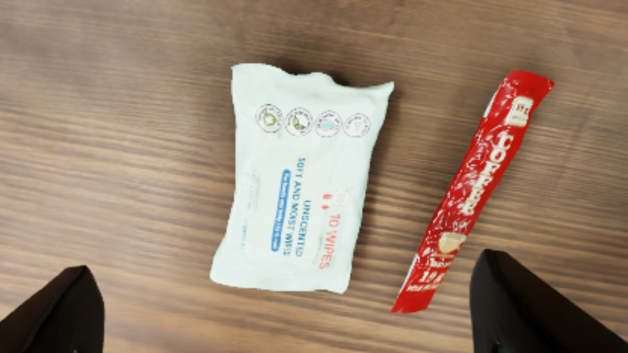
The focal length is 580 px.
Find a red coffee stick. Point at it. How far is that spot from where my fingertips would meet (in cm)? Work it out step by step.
Where the fingertips would meet: at (276, 286), depth ≈ 10.4 cm
Red coffee stick: at (507, 136), depth ≈ 30.3 cm
Forward = object depth - fingertip depth = 30.3 - 10.4 = 19.9 cm
Right of the fingertips ≈ 12.5 cm
Down from the fingertips ≈ -3.2 cm
Straight-line distance = √(forward² + right² + down²) = √(19.9² + 12.5² + (-3.2)²) = 23.7 cm
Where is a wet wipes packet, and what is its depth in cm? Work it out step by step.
Location: (284, 187)
Opposite edges: (235, 173), (365, 192)
Size in the image = √((365 - 235)² + (192 - 173)²) = 131 px
Real size ≈ 7.0 cm
Depth = focal length × real size / size in the image = 580 × 7.0 / 131 = 31.0 cm
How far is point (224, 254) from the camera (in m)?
0.31
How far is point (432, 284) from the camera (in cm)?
34.2
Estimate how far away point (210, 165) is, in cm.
32.5
